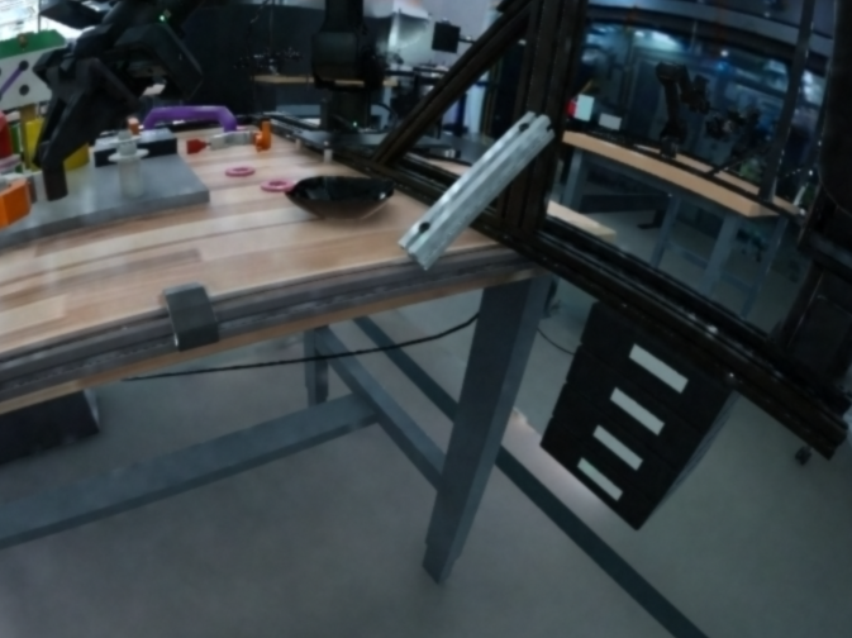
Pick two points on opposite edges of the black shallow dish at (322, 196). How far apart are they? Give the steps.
Actual span ≈ 8.7 cm
Opposite edges: (287, 198), (391, 198)
Span in pixels = 391 − 287 = 104 px
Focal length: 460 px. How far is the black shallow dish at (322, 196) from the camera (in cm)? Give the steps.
Distance = focal length × actual span / span in pixels = 460 × 8.7 / 104 = 38.5 cm
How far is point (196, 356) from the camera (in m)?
0.26
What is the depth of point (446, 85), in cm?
39.0
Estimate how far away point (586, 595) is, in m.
0.92
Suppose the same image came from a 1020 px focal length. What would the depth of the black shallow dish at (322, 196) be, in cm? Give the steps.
Distance = focal length × actual span / span in pixels = 1020 × 8.7 / 104 = 85.3 cm
